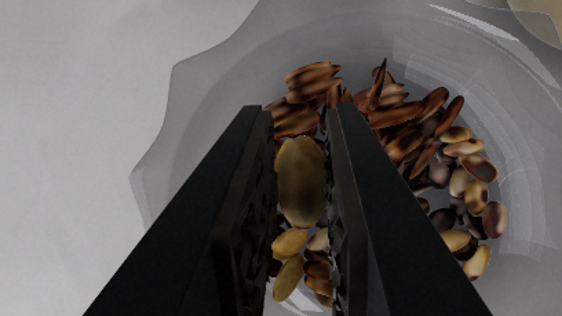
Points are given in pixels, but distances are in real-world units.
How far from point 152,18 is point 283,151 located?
15.1 centimetres

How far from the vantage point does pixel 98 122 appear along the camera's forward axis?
0.683 feet

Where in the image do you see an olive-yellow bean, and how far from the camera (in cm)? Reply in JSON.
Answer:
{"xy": [288, 271], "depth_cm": 16.9}

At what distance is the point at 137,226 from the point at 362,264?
19.5 cm

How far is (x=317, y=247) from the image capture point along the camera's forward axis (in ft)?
0.556

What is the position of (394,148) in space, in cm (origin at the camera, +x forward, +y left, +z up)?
(15.3, -5.1, 0.4)

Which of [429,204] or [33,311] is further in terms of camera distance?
[33,311]

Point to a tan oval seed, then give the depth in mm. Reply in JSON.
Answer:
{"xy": [480, 144], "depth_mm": 145}

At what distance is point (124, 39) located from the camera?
0.201 m

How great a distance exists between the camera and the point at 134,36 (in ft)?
0.654

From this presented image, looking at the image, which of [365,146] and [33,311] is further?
[33,311]

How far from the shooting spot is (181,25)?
19.3 cm

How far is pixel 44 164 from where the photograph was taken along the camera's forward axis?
0.717ft

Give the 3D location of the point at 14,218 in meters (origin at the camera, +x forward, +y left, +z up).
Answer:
(0.226, 0.161, -0.037)

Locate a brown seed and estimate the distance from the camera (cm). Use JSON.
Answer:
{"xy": [459, 100], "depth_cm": 14.4}

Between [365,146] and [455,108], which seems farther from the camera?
[455,108]

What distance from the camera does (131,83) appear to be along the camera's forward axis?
0.202m

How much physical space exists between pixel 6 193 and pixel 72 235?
5.1 centimetres

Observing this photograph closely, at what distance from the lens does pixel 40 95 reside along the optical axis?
0.216 meters

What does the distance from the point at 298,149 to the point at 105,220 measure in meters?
0.168
